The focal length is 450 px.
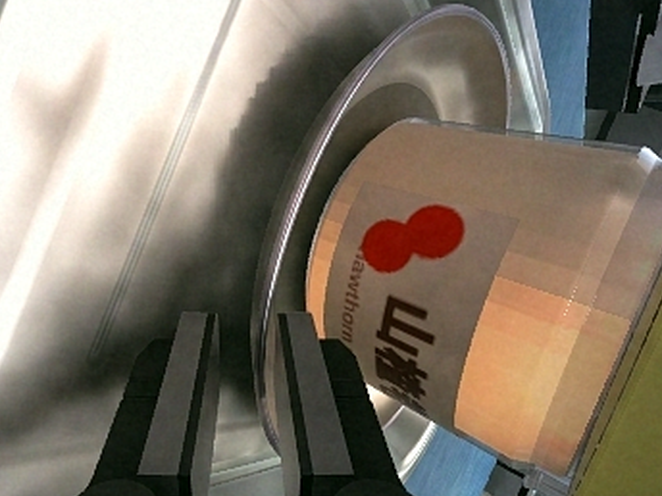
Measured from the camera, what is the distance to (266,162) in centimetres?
9.9

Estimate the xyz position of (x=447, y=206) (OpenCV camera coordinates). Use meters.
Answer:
(0.023, -0.009, 0.099)

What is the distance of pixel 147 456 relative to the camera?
0.178 ft

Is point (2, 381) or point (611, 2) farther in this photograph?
point (611, 2)

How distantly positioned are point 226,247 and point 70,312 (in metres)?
0.036

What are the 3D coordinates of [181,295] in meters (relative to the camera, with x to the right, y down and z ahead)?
(-0.032, 0.010, 0.089)

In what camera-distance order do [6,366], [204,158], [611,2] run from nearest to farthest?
[6,366] → [204,158] → [611,2]

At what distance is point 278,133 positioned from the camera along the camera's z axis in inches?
3.89

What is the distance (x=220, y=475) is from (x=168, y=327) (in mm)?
58

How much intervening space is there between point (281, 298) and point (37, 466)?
0.211ft

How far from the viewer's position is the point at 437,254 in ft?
0.317

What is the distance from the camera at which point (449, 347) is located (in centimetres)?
9.6

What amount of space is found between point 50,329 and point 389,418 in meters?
0.134

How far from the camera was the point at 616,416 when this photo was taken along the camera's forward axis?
0.258 feet

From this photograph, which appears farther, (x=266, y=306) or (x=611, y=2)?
(x=611, y=2)

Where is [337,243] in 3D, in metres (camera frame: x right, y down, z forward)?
(0.000, -0.001, 0.108)

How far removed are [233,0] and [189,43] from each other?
13 millimetres

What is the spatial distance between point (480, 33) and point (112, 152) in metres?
0.107

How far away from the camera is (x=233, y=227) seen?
3.79 inches

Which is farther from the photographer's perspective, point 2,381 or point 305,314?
point 305,314

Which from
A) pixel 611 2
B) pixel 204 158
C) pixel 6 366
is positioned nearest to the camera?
pixel 6 366

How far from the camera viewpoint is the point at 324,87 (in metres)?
0.107

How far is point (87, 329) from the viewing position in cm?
7.2
